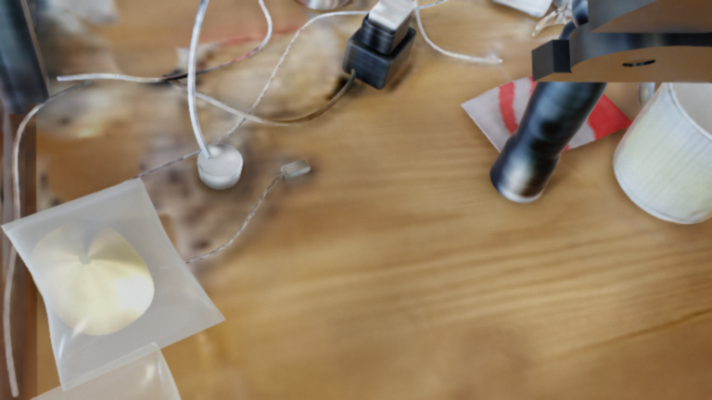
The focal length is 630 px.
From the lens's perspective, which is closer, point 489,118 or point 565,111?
point 565,111

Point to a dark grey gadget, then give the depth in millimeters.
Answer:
[549,105], 359 millimeters

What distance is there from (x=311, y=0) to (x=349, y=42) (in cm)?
7.1

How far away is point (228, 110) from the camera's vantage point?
41.4 cm

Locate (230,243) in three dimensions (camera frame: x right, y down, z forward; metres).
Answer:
(-0.073, 0.025, 0.361)

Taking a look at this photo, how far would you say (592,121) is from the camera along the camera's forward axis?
470 millimetres

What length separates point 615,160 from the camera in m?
0.446

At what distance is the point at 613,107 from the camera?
0.488 m

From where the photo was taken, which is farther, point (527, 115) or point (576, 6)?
point (527, 115)

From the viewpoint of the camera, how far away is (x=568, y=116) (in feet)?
1.177

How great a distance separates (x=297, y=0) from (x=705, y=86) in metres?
0.304

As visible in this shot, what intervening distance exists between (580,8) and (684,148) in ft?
0.431

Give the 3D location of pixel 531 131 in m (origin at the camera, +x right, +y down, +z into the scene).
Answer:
(0.106, -0.042, 0.379)

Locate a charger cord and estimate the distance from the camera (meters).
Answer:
(238,113), 0.413 meters

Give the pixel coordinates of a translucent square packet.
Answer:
(127, 260)

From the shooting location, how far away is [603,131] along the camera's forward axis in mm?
469

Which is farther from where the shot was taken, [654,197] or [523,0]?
[523,0]

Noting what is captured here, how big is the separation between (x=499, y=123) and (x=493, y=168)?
4.4 centimetres

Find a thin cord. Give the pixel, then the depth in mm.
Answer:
(203, 6), 360 mm

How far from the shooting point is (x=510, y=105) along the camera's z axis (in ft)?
1.533

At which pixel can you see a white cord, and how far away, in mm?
[125, 77], 397 mm

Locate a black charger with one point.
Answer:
(371, 46)

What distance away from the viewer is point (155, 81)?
411 mm
